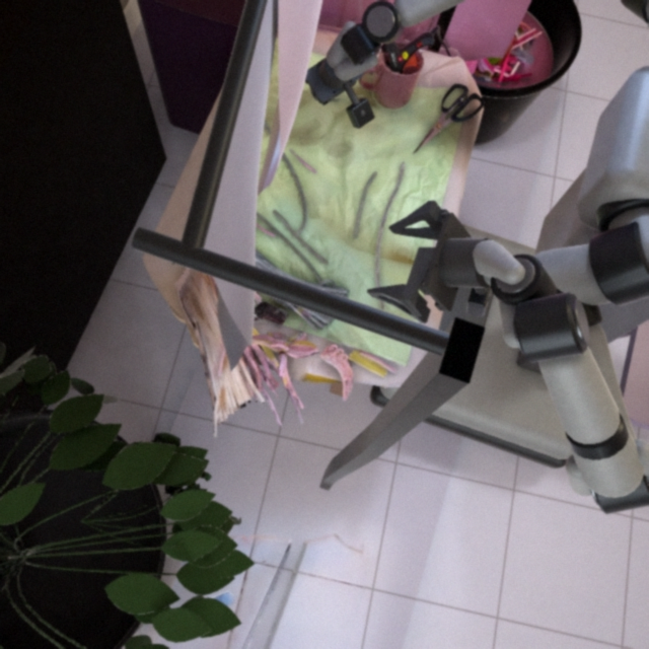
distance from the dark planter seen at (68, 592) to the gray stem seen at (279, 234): 0.71 meters
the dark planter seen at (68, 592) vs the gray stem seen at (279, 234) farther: the gray stem
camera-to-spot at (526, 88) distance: 1.64 meters
